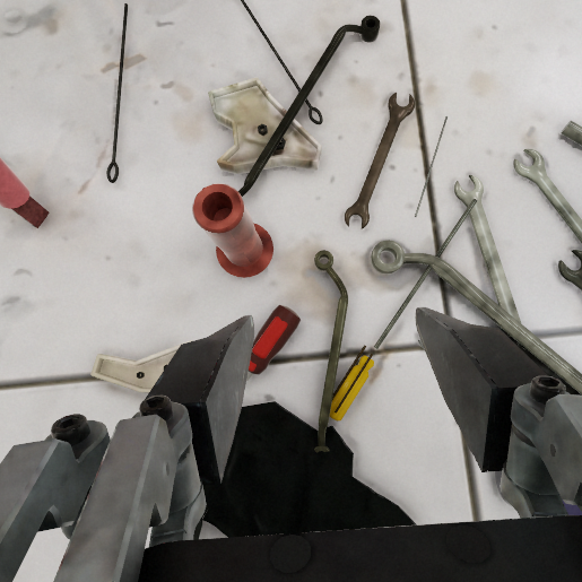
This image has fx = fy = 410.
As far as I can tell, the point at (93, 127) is 34.3 centimeters from the camera.
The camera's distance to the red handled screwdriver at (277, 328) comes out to 27.9 centimeters.
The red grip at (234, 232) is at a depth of 23.6 centimeters.
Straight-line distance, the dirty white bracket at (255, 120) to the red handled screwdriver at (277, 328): 16.4 centimeters.
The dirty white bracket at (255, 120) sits 32.4 centimeters from the camera.
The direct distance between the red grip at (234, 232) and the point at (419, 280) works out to 13.7 centimeters.
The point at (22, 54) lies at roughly 36.0 centimeters from the camera.
